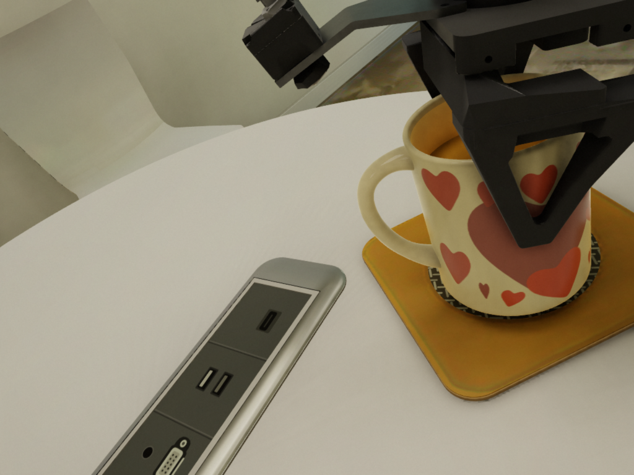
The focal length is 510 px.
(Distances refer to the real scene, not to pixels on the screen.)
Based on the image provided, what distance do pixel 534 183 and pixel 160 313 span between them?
0.293m

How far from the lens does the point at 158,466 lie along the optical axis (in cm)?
28.4

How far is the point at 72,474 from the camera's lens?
306 mm

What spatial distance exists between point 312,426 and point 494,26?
0.692ft

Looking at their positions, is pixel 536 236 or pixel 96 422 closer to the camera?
pixel 536 236

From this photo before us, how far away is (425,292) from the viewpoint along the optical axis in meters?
0.313

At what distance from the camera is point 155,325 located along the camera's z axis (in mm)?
387

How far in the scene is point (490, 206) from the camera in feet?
0.724

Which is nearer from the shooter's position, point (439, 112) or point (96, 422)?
point (439, 112)

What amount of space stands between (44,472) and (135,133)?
55.09 inches

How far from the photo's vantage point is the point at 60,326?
0.430 meters

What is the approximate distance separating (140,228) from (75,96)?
1175 millimetres

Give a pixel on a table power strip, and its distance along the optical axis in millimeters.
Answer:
[184,427], 299 millimeters

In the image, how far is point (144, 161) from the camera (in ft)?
4.862

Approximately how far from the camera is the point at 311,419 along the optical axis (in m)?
0.278

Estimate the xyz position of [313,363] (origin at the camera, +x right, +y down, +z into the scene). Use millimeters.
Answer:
(-2, 76, 306)

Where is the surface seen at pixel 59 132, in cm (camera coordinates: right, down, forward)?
(-74.1, -30.4, 146.5)
